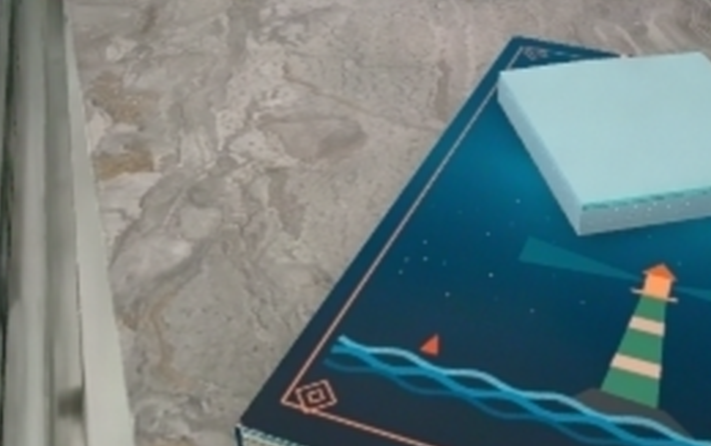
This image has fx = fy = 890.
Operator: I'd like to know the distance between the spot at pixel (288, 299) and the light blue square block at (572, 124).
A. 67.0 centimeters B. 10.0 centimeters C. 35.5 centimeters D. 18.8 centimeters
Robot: B. 10.0 centimeters
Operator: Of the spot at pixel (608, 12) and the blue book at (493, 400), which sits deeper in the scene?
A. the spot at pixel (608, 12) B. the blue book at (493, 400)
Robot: A. the spot at pixel (608, 12)
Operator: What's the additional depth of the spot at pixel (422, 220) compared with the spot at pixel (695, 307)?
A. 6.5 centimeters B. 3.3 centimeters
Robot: B. 3.3 centimeters
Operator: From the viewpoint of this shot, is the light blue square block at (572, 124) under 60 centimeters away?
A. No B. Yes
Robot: B. Yes
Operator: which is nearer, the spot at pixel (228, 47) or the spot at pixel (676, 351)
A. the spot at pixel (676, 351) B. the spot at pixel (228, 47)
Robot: A. the spot at pixel (676, 351)
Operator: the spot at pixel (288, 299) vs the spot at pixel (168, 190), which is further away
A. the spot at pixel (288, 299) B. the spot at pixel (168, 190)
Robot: B. the spot at pixel (168, 190)
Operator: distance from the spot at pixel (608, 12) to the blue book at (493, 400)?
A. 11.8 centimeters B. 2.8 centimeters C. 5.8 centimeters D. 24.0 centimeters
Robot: D. 24.0 centimeters
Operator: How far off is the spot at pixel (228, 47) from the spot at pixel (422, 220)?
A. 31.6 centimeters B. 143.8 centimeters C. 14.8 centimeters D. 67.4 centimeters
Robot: C. 14.8 centimeters
